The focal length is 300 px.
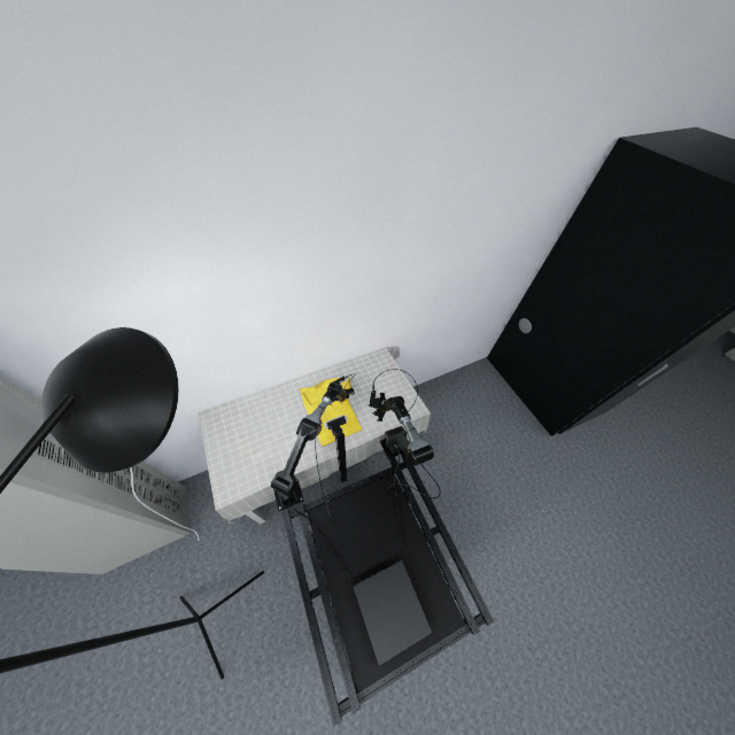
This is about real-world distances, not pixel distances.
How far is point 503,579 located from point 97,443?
229.4 centimetres

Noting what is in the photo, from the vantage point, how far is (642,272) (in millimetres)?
1567

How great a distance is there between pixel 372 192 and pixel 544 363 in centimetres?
191.1

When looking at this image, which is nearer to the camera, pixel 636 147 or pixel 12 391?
pixel 12 391

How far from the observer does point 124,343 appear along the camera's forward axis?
670 mm

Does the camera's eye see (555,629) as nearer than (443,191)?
No

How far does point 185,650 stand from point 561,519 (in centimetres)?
251.9

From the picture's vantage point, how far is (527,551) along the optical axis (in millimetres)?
2015

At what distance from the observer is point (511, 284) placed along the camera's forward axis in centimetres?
215.4

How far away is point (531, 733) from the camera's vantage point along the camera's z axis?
1536mm

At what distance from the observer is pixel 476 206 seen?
145.2cm

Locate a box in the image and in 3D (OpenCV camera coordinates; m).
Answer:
(385, 593), at (0.073, 0.925, 1.212)

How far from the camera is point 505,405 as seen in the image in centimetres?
268.1

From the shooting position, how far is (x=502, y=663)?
1.686 m

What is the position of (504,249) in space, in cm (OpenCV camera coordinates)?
(84.1, -72.1, 181.3)

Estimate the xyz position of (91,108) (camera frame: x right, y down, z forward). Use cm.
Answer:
(-65.8, -61.7, 70.4)

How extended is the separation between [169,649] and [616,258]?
333.2 centimetres

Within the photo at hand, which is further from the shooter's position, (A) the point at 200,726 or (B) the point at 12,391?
(A) the point at 200,726
